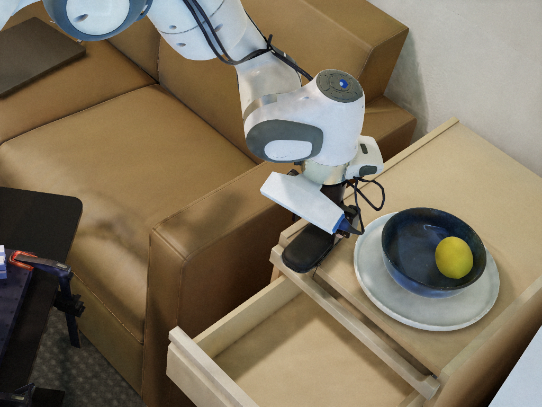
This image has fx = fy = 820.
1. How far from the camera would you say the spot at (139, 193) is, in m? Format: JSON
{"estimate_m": 1.90}
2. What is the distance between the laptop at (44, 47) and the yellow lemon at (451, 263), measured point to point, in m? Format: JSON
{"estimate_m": 1.34}
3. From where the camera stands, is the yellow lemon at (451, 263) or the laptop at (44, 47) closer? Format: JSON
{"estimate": "yellow lemon"}
